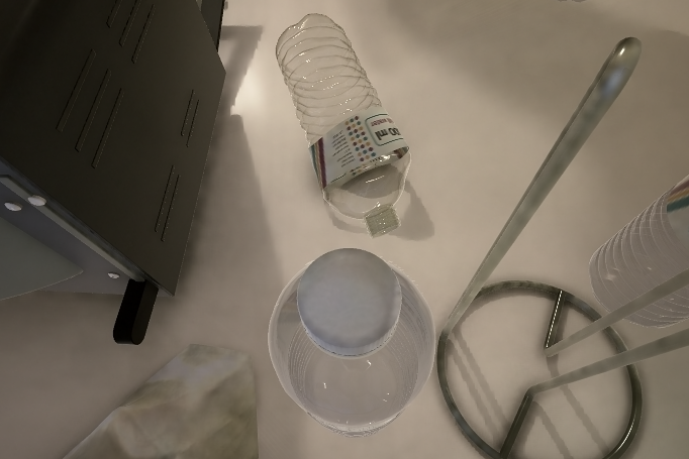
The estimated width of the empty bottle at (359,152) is seven centimetres.
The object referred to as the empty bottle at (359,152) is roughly eighteen centimetres long.
